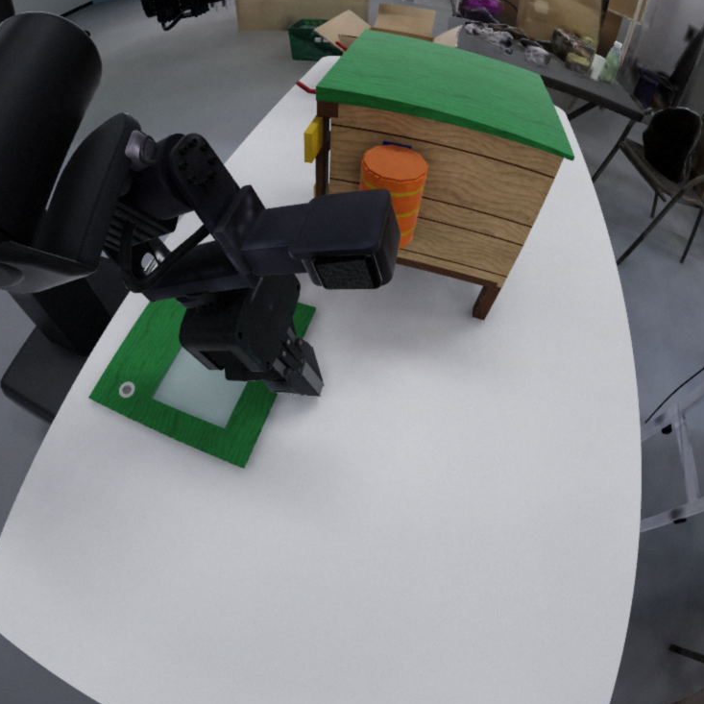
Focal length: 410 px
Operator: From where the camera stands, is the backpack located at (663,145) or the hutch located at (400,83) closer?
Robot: Closer: the hutch
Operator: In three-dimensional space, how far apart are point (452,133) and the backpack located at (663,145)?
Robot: Estimated: 188.8 centimeters.
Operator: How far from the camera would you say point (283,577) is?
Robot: About 28.7 centimeters.
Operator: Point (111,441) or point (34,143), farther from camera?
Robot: I'd go with point (111,441).
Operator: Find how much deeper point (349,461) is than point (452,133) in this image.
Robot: Around 7.7 centimeters, I think.
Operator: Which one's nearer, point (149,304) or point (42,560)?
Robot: Point (42,560) is closer to the camera.
